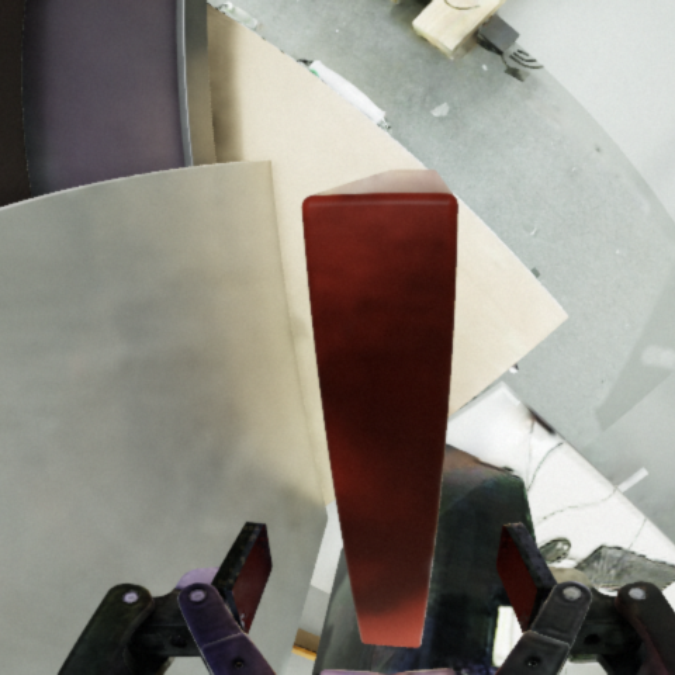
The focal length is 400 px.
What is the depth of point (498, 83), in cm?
96.5
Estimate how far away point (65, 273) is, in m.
0.119
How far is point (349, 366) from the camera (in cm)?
11.3
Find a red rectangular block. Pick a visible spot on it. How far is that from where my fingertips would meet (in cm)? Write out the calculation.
Where the fingertips would meet: pixel (384, 530), depth ≈ 14.0 cm
Red rectangular block: pixel (397, 345), depth ≈ 10.9 cm
Forward = object depth - fingertip depth = 10.9 - 14.0 = -3.1 cm
Right of the fingertips ≈ 0.3 cm
Down from the fingertips ≈ -7.2 cm
Distance = √(forward² + right² + down²) = √((-3.1)² + 0.3² + (-7.2)²) = 7.8 cm
